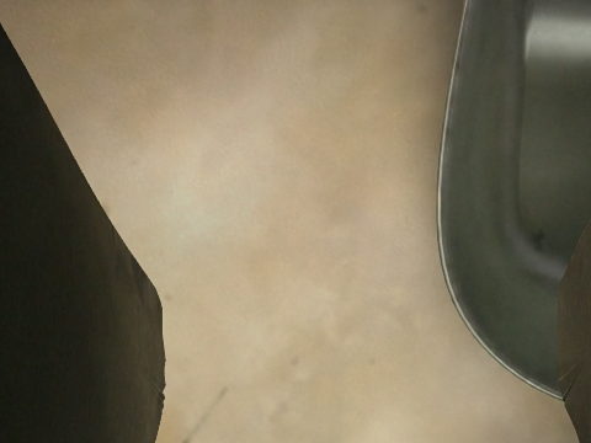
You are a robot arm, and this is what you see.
I'd like the distance from the camera to the spot at <269, 385>. In metres, please. -> Roughly 0.24 m
Range to the spot at <450, 44>? In metres, please. -> Roughly 0.22 m
Tell me how far into the scene the spot at <486, 356> sits, measured from the camera. In metres, please. -> Roughly 0.24 m
From where this photo was taken, how far away is the spot at <222, 122>? In metres, please. -> Roughly 0.23 m
Is the spot at <116, 54> less than 0.13 m from the camera? Return a boolean. -> False
